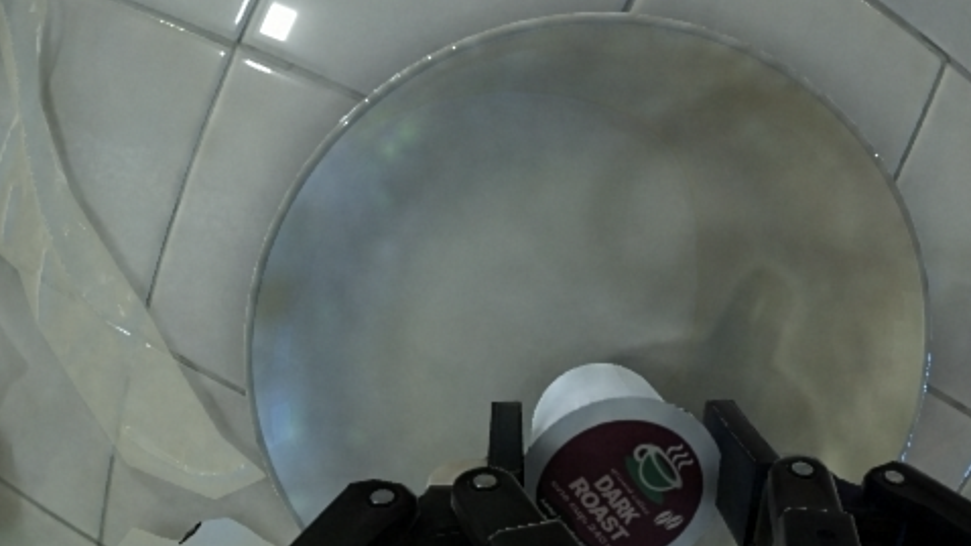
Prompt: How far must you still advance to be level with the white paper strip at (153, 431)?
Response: 2.3 in

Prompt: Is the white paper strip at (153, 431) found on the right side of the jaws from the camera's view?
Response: no

